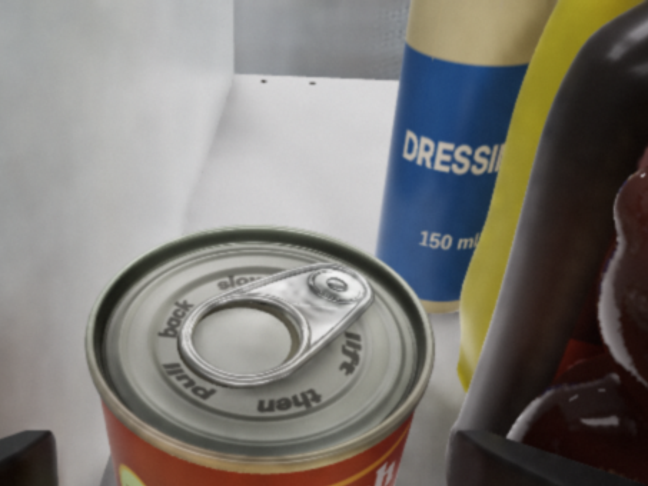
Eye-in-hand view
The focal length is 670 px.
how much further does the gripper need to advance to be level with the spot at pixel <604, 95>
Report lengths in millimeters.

Looks like 18 millimeters.

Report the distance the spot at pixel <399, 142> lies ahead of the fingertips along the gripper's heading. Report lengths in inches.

That'd be 5 inches.

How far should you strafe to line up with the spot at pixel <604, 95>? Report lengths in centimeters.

That's 6 centimeters to the right.

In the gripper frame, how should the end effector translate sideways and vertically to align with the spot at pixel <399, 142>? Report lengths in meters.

You'd move 0.05 meters to the right and 0.05 meters up.

